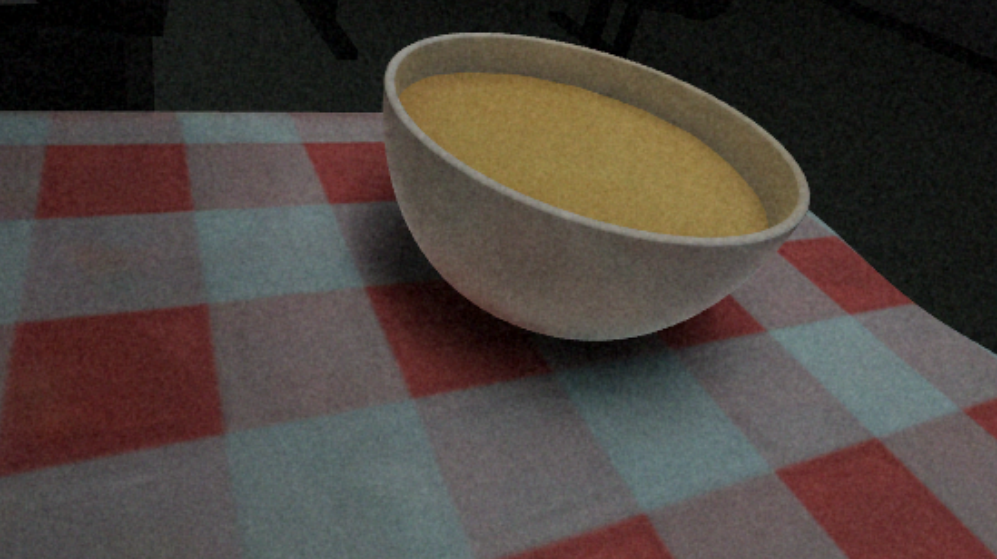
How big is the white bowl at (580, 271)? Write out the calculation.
Actual size ≈ 9.2 cm
Opposite edges: (383, 130), (769, 258)
Size in pixels = √((769 - 383)² + (258 - 130)²) = 407 px
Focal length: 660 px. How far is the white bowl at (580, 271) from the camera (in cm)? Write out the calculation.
Depth = focal length · actual size / size in pixels = 660 · 9.2 / 407 = 14.9 cm
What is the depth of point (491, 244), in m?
0.144
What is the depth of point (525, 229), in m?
0.137
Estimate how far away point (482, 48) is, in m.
0.218
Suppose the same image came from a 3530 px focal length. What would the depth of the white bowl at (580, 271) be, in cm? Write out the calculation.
Depth = focal length · actual size / size in pixels = 3530 · 9.2 / 407 = 79.8 cm
